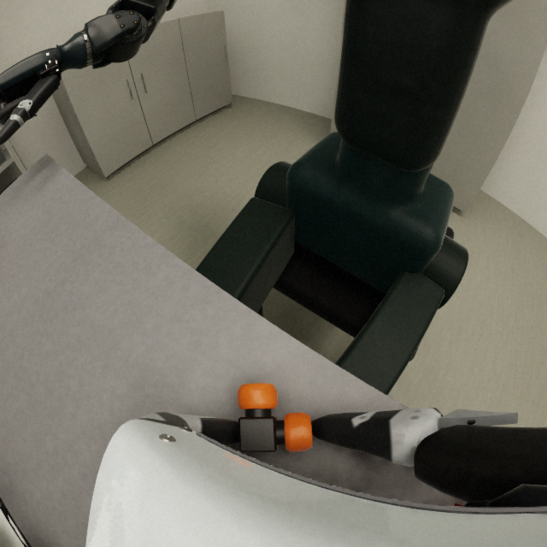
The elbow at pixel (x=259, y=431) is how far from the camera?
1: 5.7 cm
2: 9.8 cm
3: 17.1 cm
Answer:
2
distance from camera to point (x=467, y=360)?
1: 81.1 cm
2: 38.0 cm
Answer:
1
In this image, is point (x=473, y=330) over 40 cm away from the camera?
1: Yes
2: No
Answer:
1
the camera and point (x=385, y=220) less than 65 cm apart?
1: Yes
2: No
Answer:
1
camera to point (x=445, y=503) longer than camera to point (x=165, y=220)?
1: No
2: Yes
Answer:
1
